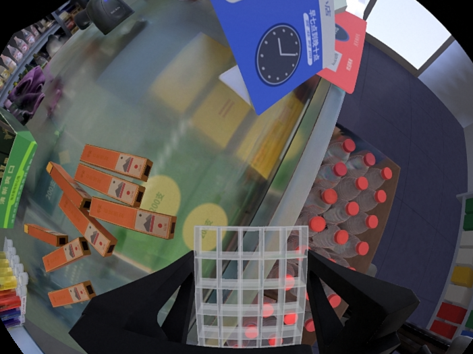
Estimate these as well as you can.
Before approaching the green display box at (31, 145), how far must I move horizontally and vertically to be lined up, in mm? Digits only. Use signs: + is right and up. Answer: -292, 89
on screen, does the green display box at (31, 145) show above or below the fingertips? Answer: above
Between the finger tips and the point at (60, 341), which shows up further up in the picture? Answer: the finger tips
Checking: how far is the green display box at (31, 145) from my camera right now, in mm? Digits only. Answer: 137
